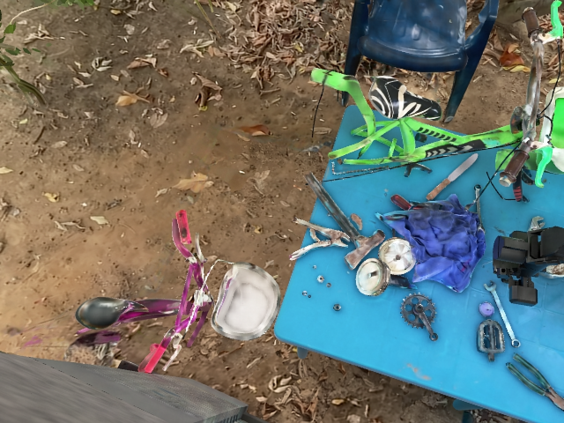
The round silvery disc @ <400, 263> lies at a distance from the dark blue plastic chair @ <382, 28> of about 1.1 metres.
In this image, the depth of the combination wrench @ <506, 322> is roughly 1.4 metres.
Seen from the camera, the blue cloth @ <458, 234> lies at a depth of 1.4 metres.
The hammer @ <377, 238> is at a depth of 1.4 metres.
Depth-wise, the dark blue plastic chair @ <382, 28> exceeds the round silvery disc @ <400, 263> by 0.7 metres.
The range from the camera to pixel <289, 4> is 2.6 metres.
